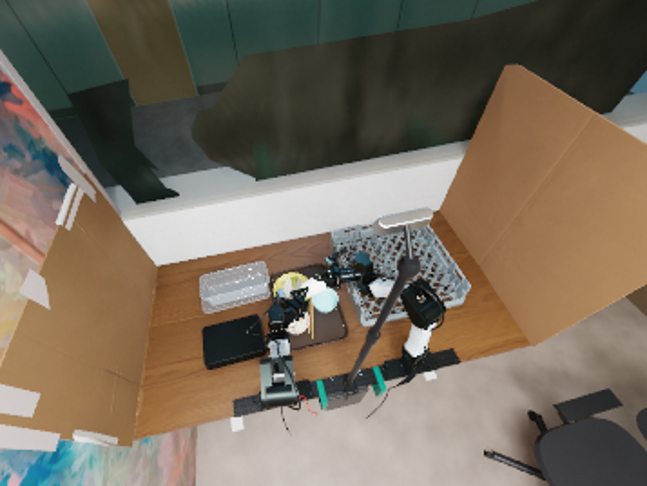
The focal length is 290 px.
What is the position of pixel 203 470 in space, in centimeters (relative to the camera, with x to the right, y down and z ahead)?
(-68.9, 127.4, 148.7)

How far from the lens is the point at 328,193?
4.610 feet

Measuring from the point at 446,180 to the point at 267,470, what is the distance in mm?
1828

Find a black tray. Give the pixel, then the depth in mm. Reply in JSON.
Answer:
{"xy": [225, 347], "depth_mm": 1146}

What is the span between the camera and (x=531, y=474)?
1.558 m

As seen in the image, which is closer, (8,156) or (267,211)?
(8,156)

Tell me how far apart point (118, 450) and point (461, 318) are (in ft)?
4.665

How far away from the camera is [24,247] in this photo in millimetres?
654

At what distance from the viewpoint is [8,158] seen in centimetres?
66.0

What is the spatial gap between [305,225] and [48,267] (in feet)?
3.486

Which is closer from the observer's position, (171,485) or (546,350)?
(171,485)

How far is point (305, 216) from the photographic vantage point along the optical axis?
148.1 centimetres

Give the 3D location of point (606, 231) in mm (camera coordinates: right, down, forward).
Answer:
(795, -29, 954)

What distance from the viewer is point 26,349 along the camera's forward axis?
601mm

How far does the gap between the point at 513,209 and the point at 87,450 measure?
168.9cm

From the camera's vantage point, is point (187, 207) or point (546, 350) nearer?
point (187, 207)

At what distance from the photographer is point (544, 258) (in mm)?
1163

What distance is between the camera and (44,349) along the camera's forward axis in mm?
652

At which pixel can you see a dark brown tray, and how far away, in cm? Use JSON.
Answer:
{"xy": [323, 327], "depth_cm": 127.3}

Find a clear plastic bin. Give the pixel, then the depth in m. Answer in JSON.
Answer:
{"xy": [258, 281], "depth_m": 1.397}
